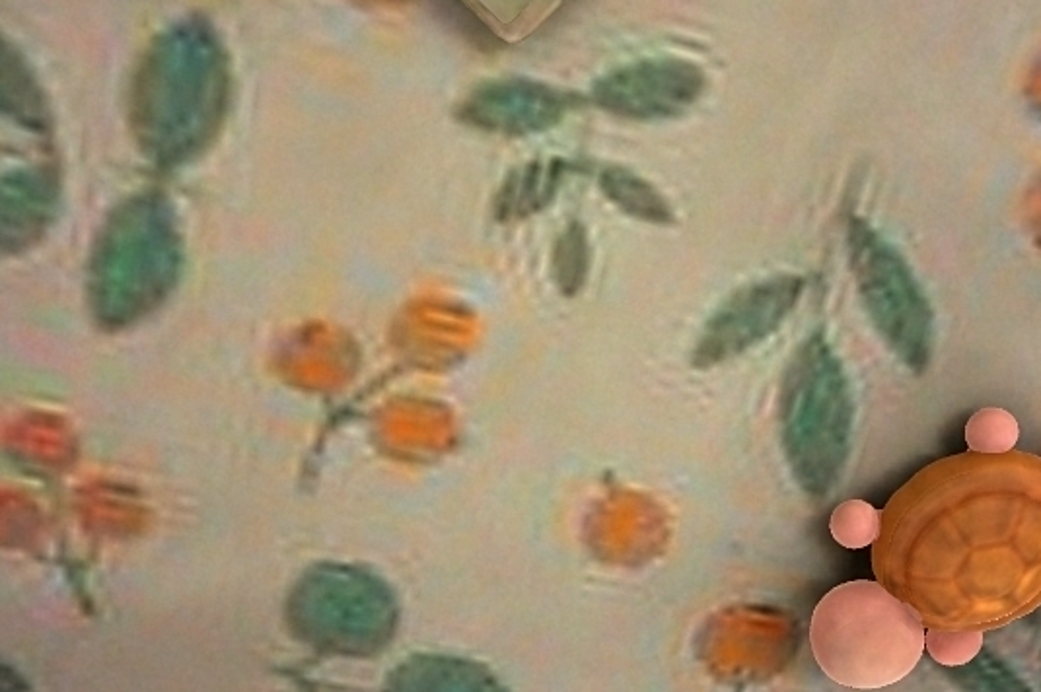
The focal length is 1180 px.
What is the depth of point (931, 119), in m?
0.28
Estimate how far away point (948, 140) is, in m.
0.28
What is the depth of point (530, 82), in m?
0.27
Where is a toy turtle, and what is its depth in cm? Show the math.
Pixel: (991, 531)
Edges: (904, 486), (1000, 625)
Apparent span = √((1000 - 904)² + (625 - 486)²) = 169 px
Actual span ≈ 4.5 cm
Distance = focal length · actual span / apparent span = 1180 · 4.5 / 169 = 31.4 cm
